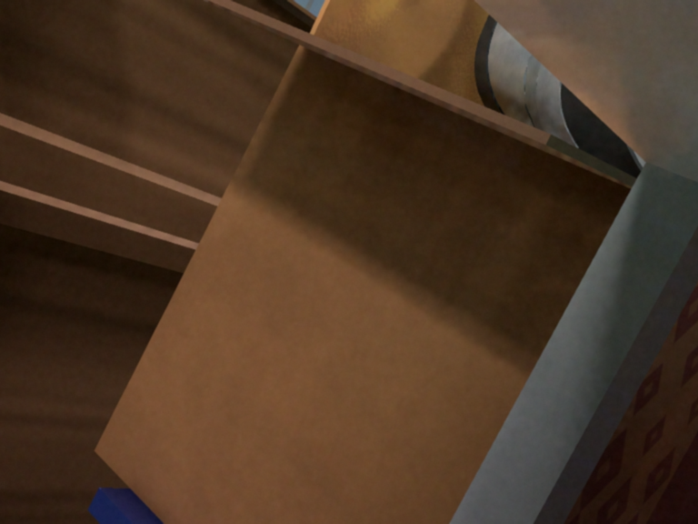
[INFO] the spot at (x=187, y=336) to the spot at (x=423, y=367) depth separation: 9.4 centimeters
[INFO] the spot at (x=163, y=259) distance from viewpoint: 109.3 centimeters
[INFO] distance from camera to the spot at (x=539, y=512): 30.1 centimeters
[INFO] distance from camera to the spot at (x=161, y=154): 105.5 centimeters
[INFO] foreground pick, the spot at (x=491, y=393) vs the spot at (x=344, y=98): The spot at (x=491, y=393)
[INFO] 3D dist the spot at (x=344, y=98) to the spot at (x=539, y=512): 26.5 centimeters
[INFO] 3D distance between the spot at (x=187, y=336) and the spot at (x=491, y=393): 19.3 centimeters
